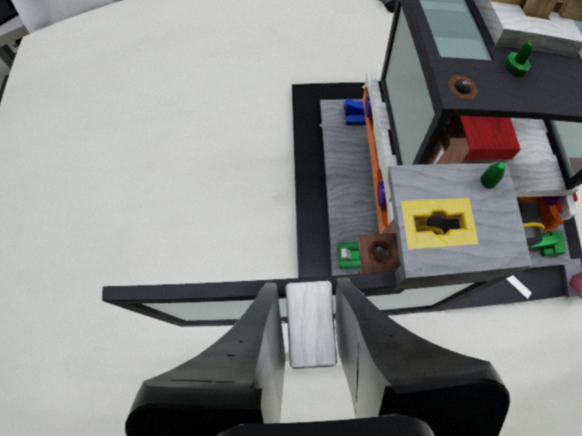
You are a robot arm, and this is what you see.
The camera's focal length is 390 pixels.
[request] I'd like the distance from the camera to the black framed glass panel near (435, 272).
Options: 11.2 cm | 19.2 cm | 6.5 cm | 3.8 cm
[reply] 11.2 cm
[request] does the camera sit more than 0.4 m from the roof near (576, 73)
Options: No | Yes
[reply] No
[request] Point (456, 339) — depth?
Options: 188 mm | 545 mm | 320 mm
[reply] 320 mm
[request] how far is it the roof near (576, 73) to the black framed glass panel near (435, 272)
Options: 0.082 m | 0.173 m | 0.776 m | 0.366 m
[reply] 0.173 m
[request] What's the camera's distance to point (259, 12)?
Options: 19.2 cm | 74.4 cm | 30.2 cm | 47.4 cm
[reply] 47.4 cm
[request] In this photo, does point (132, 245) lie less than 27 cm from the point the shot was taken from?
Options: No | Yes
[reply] No
